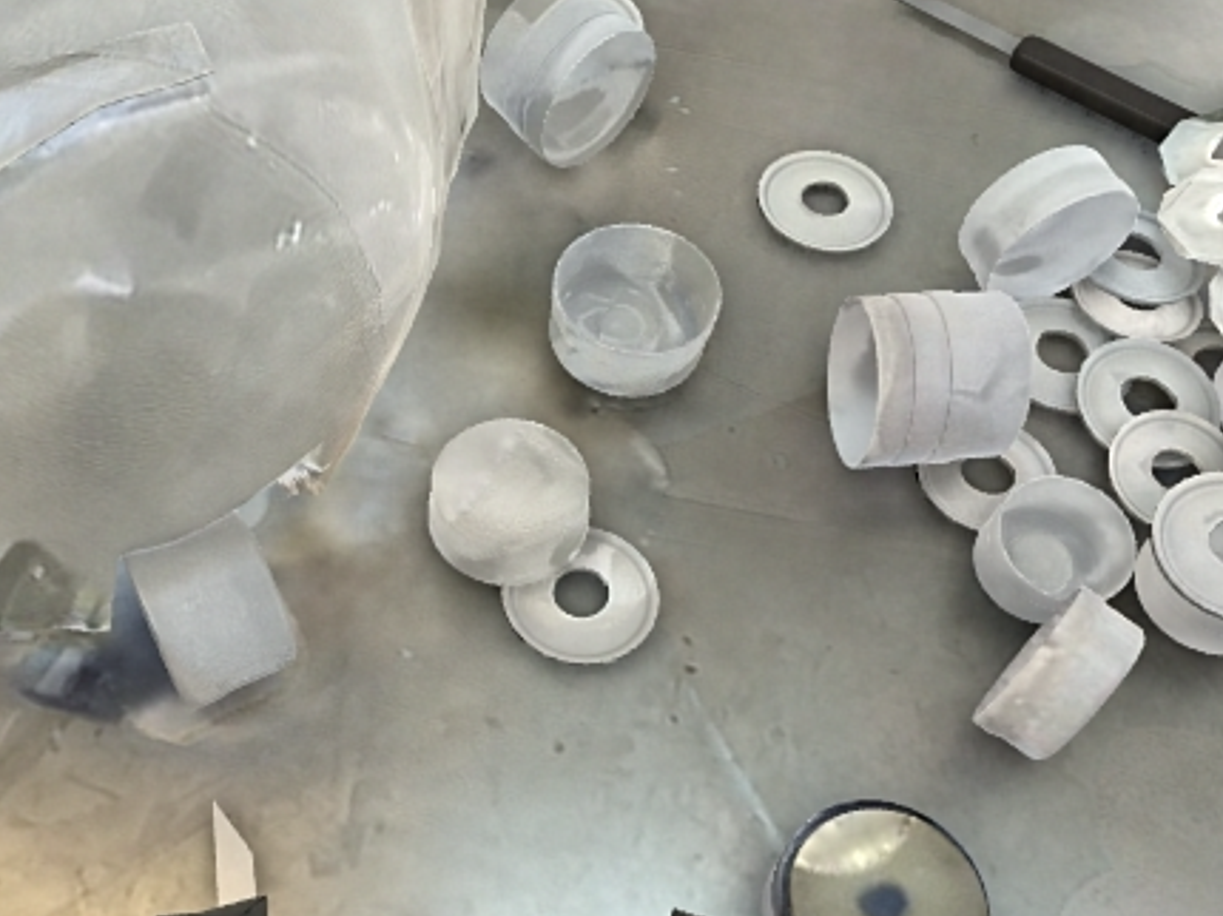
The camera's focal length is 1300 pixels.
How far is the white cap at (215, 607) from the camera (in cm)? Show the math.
Physical span ≈ 3.9 cm
Edge pixels: (154, 634), (275, 582)
Span in the image = √((275 − 154)² + (634 − 582)²) = 132 px
Distance = focal length × physical span ÷ span in the image = 1300 × 3.9 ÷ 132 = 38.4 cm
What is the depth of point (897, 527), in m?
0.466
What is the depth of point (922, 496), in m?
0.473
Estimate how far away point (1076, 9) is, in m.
0.591
